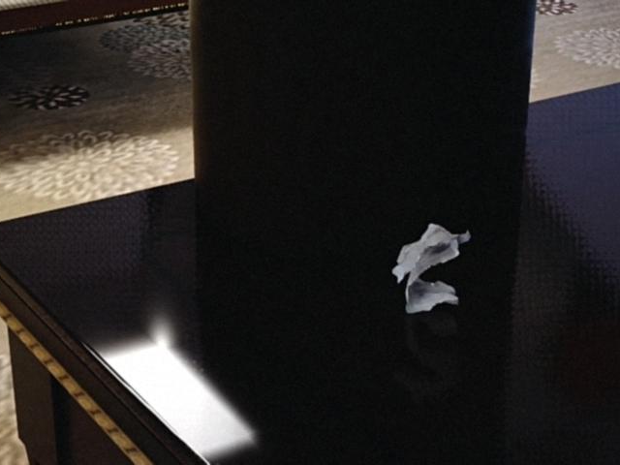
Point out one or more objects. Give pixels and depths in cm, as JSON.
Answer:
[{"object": "crumpled wrapper", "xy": [437, 240], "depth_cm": 72.2}]

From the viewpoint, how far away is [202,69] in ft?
2.681

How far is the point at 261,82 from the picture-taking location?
2.546ft

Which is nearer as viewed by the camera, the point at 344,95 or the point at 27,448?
the point at 344,95

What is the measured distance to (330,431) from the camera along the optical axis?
0.637m

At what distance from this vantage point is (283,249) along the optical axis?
0.812 metres

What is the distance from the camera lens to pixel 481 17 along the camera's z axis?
763 millimetres

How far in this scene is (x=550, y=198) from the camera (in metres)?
0.902

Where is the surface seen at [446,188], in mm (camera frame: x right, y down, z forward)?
(82, -26, 796)

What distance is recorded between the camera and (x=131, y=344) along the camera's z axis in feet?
2.342

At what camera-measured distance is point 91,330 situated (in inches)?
28.64

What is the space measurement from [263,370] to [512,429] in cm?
13.4

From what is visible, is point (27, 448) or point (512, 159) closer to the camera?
point (512, 159)

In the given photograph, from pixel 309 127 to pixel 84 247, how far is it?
6.49 inches

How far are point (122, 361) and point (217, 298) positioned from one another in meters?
0.085

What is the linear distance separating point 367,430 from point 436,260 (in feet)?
0.438

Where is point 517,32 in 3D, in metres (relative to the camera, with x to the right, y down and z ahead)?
(0.125, -0.120, 0.794)

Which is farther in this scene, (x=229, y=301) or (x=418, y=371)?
(x=229, y=301)
